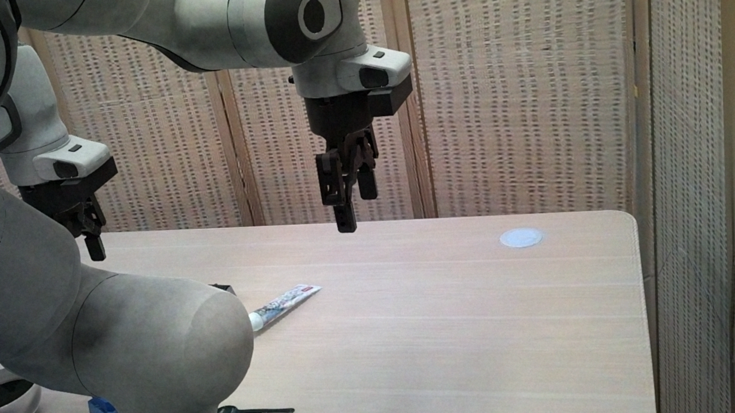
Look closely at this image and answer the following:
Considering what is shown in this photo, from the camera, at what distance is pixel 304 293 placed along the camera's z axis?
1.388 m

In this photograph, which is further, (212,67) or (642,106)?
(642,106)

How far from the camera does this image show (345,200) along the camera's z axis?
87.5 cm

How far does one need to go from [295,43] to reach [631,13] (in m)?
1.015

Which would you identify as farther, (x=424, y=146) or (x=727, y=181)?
(x=424, y=146)

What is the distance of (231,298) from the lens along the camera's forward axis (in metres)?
0.656

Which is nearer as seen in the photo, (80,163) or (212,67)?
(212,67)

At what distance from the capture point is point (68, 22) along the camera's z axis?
0.558m

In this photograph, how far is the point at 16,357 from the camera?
0.582 m

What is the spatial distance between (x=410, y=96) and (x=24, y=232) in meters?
1.258

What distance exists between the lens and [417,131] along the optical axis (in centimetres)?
175.7

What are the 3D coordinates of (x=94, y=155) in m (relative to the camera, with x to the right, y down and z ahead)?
(-0.350, -0.066, 1.010)

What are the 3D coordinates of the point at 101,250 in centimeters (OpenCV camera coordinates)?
(-38.6, 6.4, 114.0)

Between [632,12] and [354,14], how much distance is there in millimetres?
899

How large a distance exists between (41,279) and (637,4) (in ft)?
4.309

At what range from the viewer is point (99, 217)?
113.8cm

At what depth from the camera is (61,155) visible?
99.6 cm
